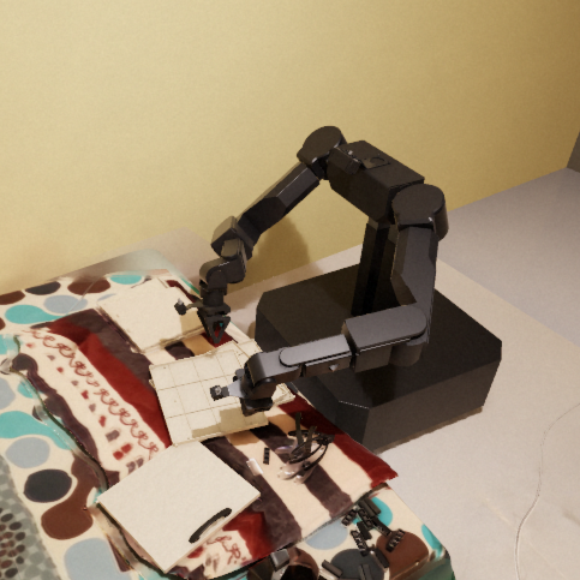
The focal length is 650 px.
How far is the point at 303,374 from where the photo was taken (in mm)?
1449

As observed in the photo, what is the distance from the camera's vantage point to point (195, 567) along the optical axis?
4.192ft

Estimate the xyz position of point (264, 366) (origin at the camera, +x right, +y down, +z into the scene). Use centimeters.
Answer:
(-6.1, 16.8, 139.0)

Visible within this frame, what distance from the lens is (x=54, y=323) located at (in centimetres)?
189.1

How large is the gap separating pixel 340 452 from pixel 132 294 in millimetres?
850

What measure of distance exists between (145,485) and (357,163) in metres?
0.94

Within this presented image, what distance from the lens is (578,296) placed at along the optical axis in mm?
2838

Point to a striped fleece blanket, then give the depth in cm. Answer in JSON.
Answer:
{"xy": [121, 431], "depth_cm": 155.8}

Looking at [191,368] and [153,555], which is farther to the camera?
[191,368]

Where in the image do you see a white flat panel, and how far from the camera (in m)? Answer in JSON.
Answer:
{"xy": [161, 518], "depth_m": 1.366}

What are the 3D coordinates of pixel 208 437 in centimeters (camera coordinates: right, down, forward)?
(-20.4, 36.4, 155.6)

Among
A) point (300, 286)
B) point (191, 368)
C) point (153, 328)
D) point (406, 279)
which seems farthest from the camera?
point (300, 286)

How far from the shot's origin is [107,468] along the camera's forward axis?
147.4 cm

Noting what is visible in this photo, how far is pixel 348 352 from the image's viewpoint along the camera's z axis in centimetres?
141.2

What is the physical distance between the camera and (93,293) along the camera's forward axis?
201.6 centimetres

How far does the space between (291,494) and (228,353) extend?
1.537 ft

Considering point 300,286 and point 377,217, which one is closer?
point 377,217

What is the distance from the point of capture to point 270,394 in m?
1.44

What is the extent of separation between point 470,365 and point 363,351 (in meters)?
0.79
